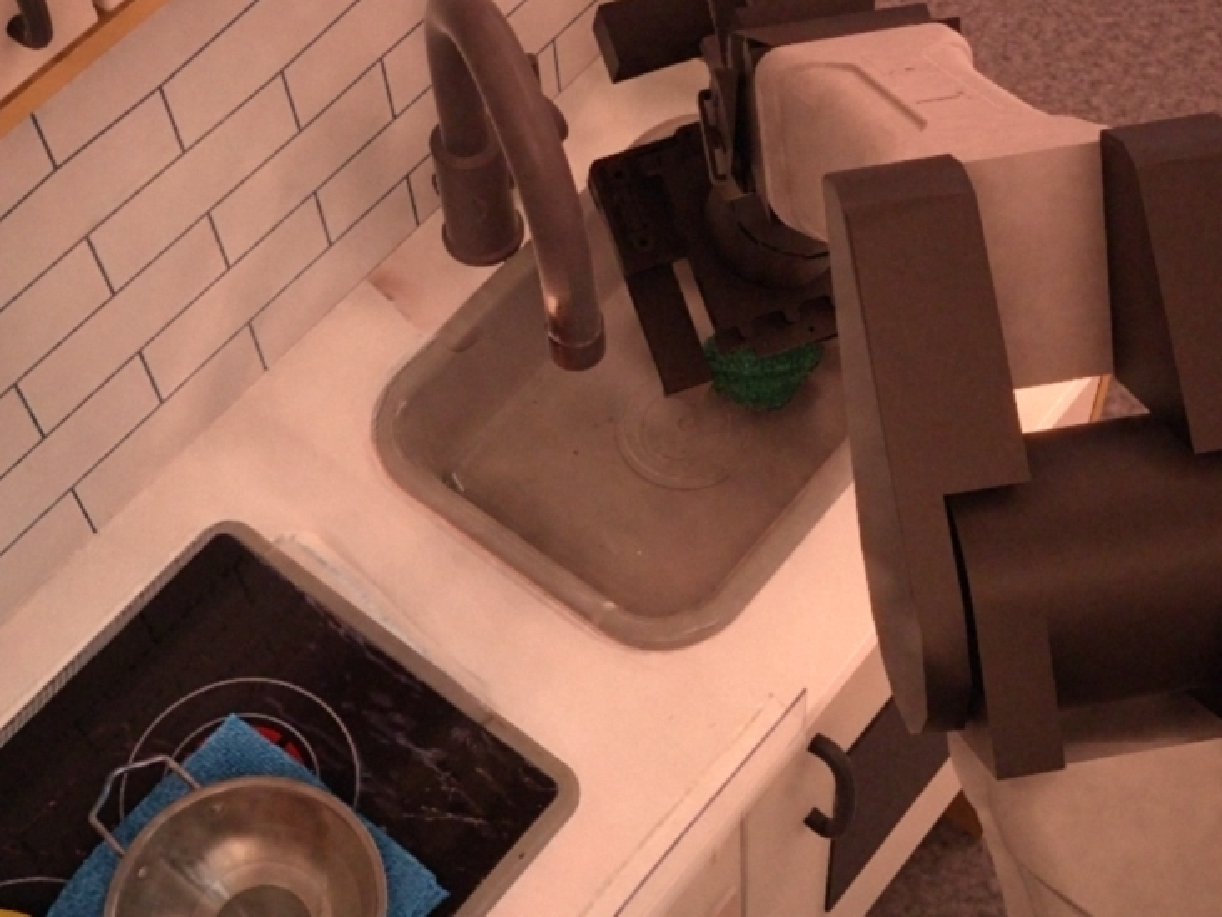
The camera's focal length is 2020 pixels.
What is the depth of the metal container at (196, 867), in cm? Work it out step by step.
Physical size ≈ 9.6 cm
Edge pixels: (100, 835), (370, 835)
Size in the image = 370 − 100 = 270 px
Depth = focal length × physical size ÷ size in the image = 2020 × 9.6 ÷ 270 = 71.8 cm
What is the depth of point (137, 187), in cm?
73.6
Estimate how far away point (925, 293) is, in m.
0.428
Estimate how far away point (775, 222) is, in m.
0.639
